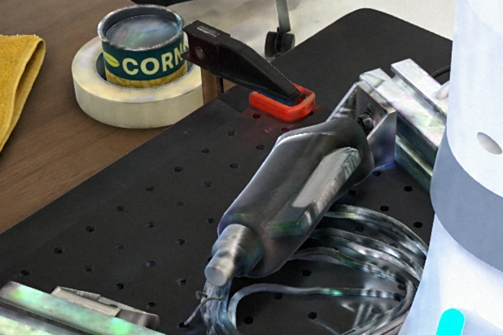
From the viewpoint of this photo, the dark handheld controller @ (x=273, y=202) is 670mm away.
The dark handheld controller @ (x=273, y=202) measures 45mm across.
